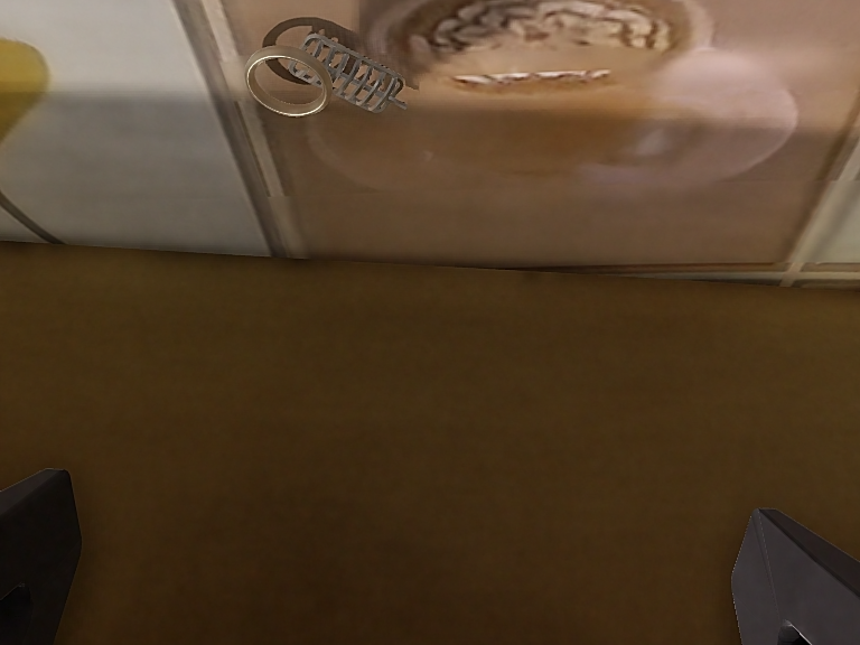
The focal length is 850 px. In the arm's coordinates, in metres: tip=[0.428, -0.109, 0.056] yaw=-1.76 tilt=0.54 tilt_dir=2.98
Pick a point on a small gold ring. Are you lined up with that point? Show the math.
Small gold ring: pixel (306, 65)
Where the gripper would land: (424, 153)
Error right in the image: about -0.018 m
Error up in the image: about 0.025 m
Image right, in the arm's axes = (cos(yaw), sin(yaw)) = (cos(-1.76), sin(-1.76)) = (-0.188, -0.982)
Image up, in the arm's axes = (-sin(yaw), cos(yaw)) = (0.982, -0.188)
Move = error right * image right + error up * image up = -0.018 * (-0.188, -0.982) + 0.025 * (0.982, -0.188) = (0.028, 0.013) m
New position = tip + move = (0.428, -0.109) + (0.028, 0.013) = (0.456, -0.096) m
Length of the move = sqrt(0.028^2 + 0.013^2) = 0.031 m
Lined up (within 0.02 m)? 0.031 >= 0.02, so no
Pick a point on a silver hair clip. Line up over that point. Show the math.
Silver hair clip: pixel (382, 102)
Where the gripper would land: (424, 153)
Error right in the image: about -0.007 m
Error up in the image: about 0.017 m
Image right, in the arm's axes = (cos(yaw), sin(yaw)) = (cos(-1.76), sin(-1.76)) = (-0.188, -0.982)
Image up, in the arm's axes = (-sin(yaw), cos(yaw)) = (0.982, -0.188)
Move = error right * image right + error up * image up = -0.007 * (-0.188, -0.982) + 0.017 * (0.982, -0.188) = (0.018, 0.004) m
New position = tip + move = (0.428, -0.109) + (0.018, 0.004) = (0.446, -0.105) m
Length of the move = sqrt(0.018^2 + 0.004^2) = 0.018 m
Lined up already (within 0.02 m)? 0.018 < 0.02, so yes
